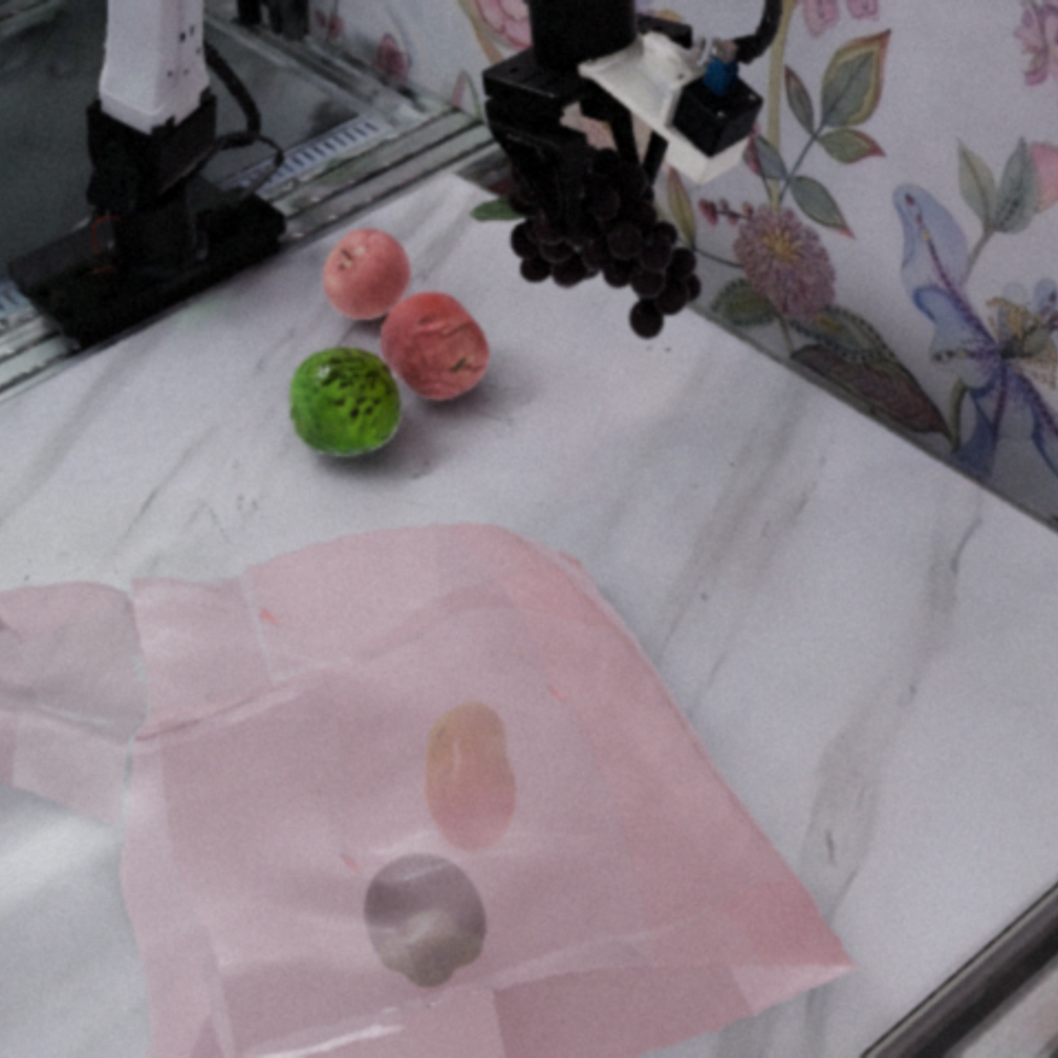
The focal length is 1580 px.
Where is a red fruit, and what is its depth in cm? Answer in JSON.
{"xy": [419, 329], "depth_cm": 104.2}
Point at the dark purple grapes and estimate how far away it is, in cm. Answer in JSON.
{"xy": [618, 228], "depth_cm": 89.6}
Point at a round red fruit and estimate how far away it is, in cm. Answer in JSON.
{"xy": [355, 287], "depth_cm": 110.9}
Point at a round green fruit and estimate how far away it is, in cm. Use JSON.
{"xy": [353, 415], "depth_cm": 100.9}
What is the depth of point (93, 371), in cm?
114.7
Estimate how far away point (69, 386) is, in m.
1.14
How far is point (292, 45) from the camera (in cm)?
146.5
